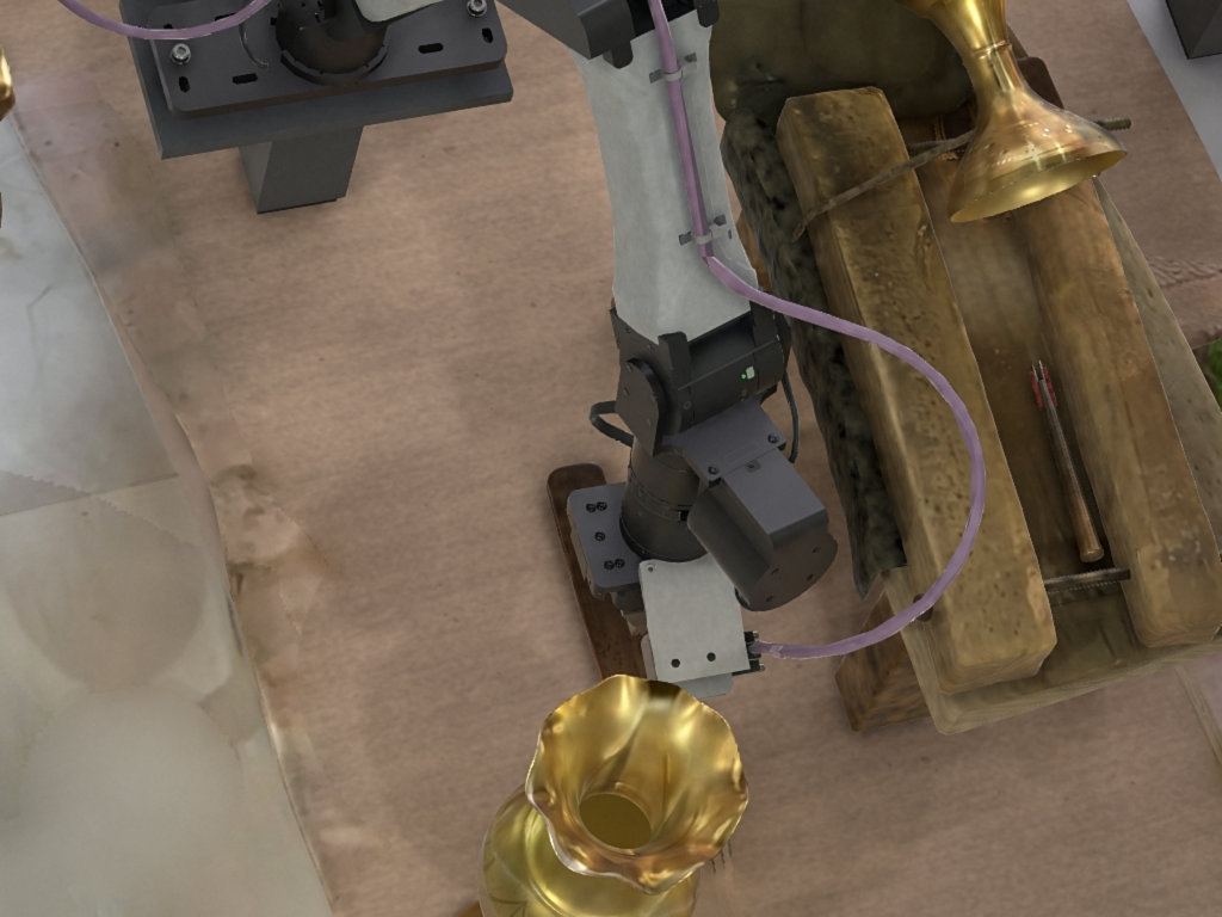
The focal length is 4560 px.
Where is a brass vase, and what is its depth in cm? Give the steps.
Pixel: (653, 795)
Edge pixels: (526, 780), (700, 866)
Size in pixels = √((700 − 526)² + (866 − 780)²) = 194 px
Physical size ≈ 9.7 cm
Depth = focal length × physical size / size in pixels = 4560 × 9.7 / 194 = 228.0 cm
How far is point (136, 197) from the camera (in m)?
2.753
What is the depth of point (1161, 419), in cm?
250.6
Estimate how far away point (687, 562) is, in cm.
247.0
